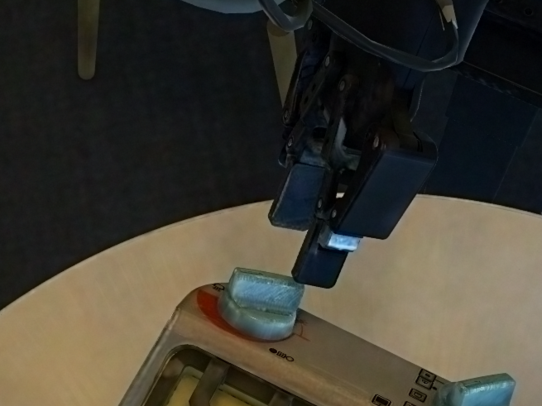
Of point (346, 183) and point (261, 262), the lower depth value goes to point (346, 183).
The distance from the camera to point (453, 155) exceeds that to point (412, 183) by 995 millimeters.
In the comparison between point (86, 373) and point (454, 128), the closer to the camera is point (86, 373).
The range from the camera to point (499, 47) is 1224 millimeters.
